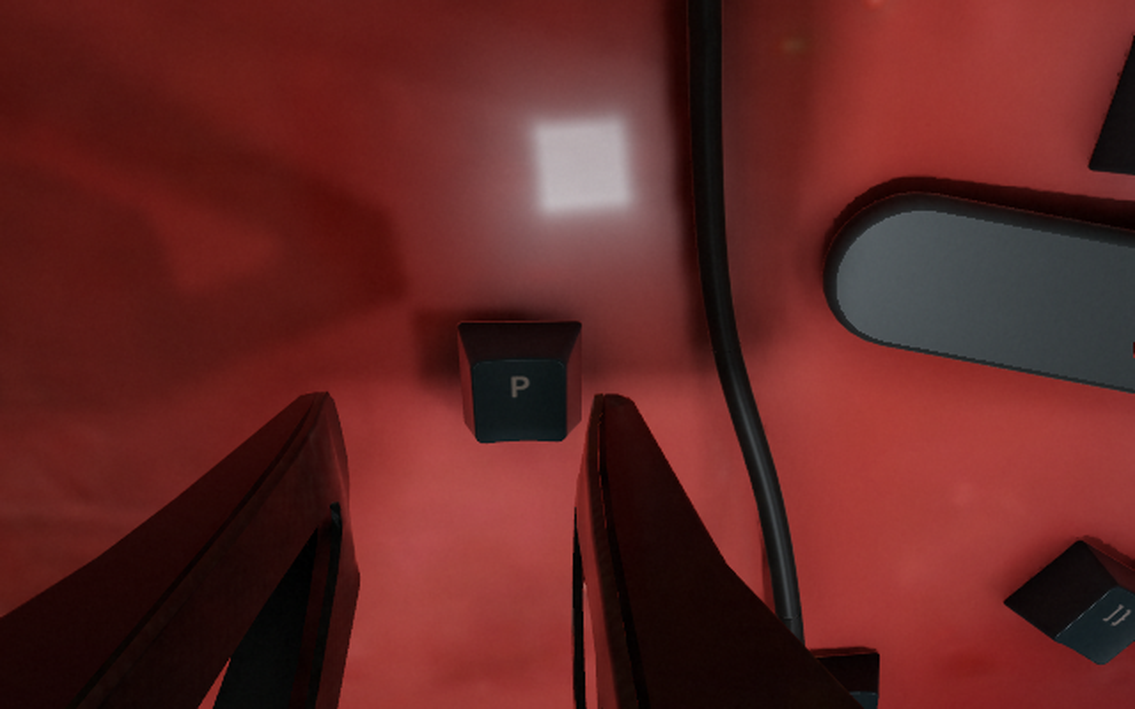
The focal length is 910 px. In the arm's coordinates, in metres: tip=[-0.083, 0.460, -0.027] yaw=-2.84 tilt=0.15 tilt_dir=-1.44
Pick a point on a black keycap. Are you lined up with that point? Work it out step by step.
Black keycap: at (511, 369)
Where the gripper would land: (477, 299)
Gap right in the image: about 0.005 m
Gap up in the image: about -0.005 m
Image right, in the arm's axes = (cos(yaw), sin(yaw)) = (cos(-2.84), sin(-2.84)) = (-0.955, -0.297)
Image up, in the arm's axes = (-sin(yaw), cos(yaw)) = (0.297, -0.955)
Move = gap right * image right + gap up * image up = 0.005 * (-0.955, -0.297) + (-0.005) * (0.297, -0.955) = (-0.006, 0.003) m
New position = tip + move = (-0.083, 0.460) + (-0.006, 0.003) = (-0.089, 0.463) m
Distance to move = sqrt((-0.006)^2 + 0.003^2) = 0.007 m
Lined up (within 0.02 m)? 0.007 < 0.02, so yes
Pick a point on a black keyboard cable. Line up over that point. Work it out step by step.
Black keyboard cable: at (790, 612)
Where the gripper would land: (477, 299)
Gap right in the image: about 0.047 m
Gap up in the image: about -0.048 m
Image right, in the arm's axes = (cos(yaw), sin(yaw)) = (cos(-2.84), sin(-2.84)) = (-0.955, -0.297)
Image up, in the arm's axes = (-sin(yaw), cos(yaw)) = (0.297, -0.955)
Move = gap right * image right + gap up * image up = 0.047 * (-0.955, -0.297) + (-0.048) * (0.297, -0.955) = (-0.059, 0.032) m
New position = tip + move = (-0.083, 0.460) + (-0.059, 0.032) = (-0.142, 0.492) m
Distance to move = sqrt((-0.059)^2 + 0.032^2) = 0.067 m
Lined up before the move (within 0.02 m)? 0.067 >= 0.02, so no
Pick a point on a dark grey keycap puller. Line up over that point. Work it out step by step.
Dark grey keycap puller: at (997, 277)
Where the gripper would land: (477, 299)
Gap right in the image: about 0.070 m
Gap up in the image: about 0.006 m
Image right, in the arm's axes = (cos(yaw), sin(yaw)) = (cos(-2.84), sin(-2.84)) = (-0.955, -0.297)
Image up, in the arm's axes = (-sin(yaw), cos(yaw)) = (0.297, -0.955)
Move = gap right * image right + gap up * image up = 0.070 * (-0.955, -0.297) + 0.006 * (0.297, -0.955) = (-0.065, -0.027) m
New position = tip + move = (-0.083, 0.460) + (-0.065, -0.027) = (-0.148, 0.433) m
Distance to move = sqrt((-0.065)^2 + (-0.027)^2) = 0.070 m
Lined up before the move (within 0.02 m)? 0.070 >= 0.02, so no
